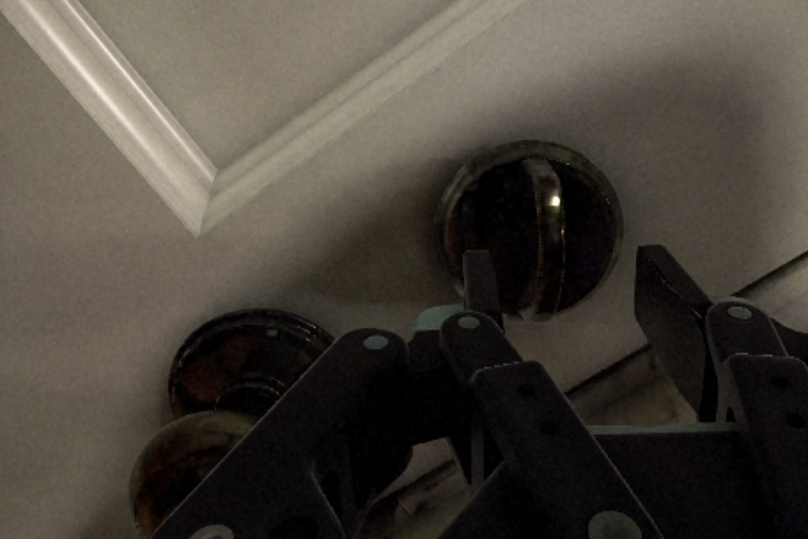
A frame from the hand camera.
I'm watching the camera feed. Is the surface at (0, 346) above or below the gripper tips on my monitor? below
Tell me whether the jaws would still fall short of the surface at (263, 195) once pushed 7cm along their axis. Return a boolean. false
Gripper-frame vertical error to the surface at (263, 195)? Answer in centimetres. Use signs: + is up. 1
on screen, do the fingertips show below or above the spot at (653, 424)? above
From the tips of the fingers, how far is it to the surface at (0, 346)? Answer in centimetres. 20
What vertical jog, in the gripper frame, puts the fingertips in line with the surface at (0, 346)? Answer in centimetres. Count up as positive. -4
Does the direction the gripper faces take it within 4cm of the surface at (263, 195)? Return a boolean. false
